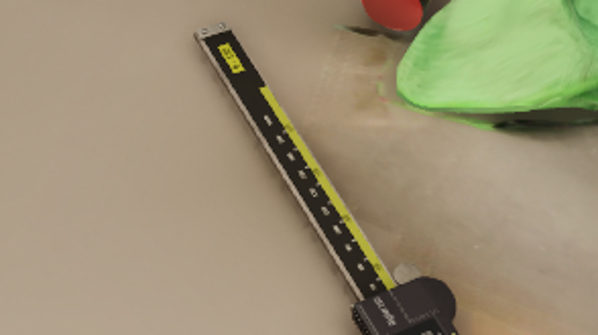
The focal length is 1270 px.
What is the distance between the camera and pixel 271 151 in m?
0.517

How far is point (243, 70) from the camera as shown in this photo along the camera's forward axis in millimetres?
543

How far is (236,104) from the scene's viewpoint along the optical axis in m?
0.534

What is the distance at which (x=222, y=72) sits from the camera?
0.542 meters

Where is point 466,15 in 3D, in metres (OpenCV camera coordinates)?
(0.073, -0.066, 0.554)

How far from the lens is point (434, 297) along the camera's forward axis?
0.467 meters

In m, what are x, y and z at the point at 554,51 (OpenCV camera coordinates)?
(0.105, -0.048, 0.522)

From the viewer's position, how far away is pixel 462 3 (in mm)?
556

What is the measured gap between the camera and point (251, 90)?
21.12 inches

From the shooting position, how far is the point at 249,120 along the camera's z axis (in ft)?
1.727

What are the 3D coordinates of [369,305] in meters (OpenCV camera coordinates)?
(0.026, 0.051, 0.463)

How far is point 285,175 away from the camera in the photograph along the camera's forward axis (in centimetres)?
50.9
